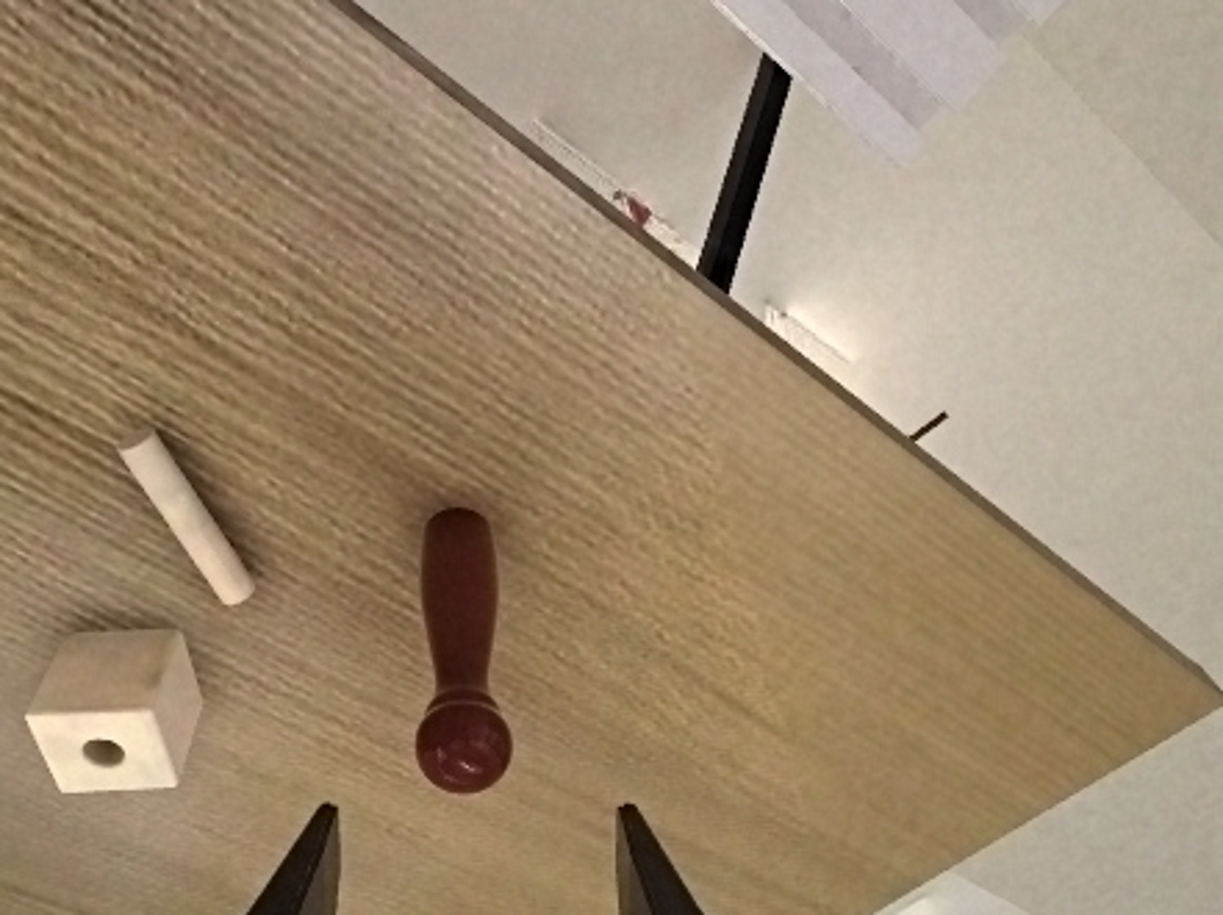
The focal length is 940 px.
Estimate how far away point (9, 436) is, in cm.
21.0
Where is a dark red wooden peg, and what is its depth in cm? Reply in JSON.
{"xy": [450, 744], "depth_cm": 16.7}
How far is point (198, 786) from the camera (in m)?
0.28
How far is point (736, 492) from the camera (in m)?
0.22
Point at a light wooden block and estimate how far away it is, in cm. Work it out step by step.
Pixel: (142, 702)
Endpoints: (25, 714), (202, 706)
Size in the image = sqrt((202 - 25)^2 + (714 - 706)^2) = 177 px
Actual size ≈ 4.5 cm
Depth = focal length * actual size / size in the image = 940 * 4.5 / 177 = 23.9 cm
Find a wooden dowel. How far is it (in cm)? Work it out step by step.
Pixel: (206, 533)
Endpoints: (130, 432), (242, 601)
Size in the image = sqrt((242 - 130)^2 + (601 - 432)^2) = 203 px
Actual size ≈ 4.9 cm
Depth = focal length * actual size / size in the image = 940 * 4.9 / 203 = 22.7 cm
